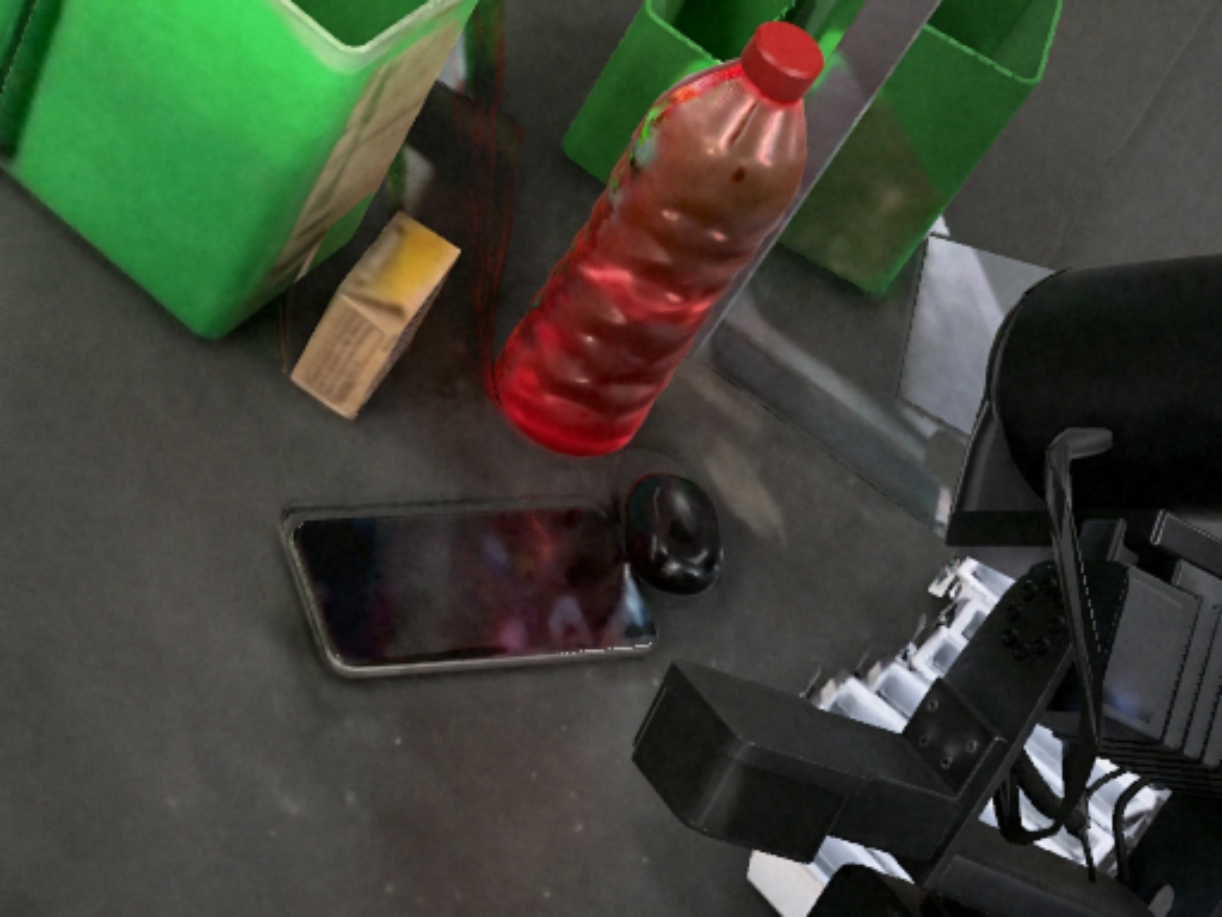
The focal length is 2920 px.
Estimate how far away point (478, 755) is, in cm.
128.8
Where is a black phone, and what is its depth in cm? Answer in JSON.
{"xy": [485, 595], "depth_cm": 133.2}
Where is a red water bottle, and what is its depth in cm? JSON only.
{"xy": [686, 187], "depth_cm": 127.9}
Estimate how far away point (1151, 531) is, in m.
0.77
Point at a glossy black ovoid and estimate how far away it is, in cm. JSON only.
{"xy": [676, 545], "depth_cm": 137.4}
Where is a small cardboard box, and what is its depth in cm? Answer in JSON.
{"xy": [366, 294], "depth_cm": 133.1}
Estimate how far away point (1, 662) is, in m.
1.21
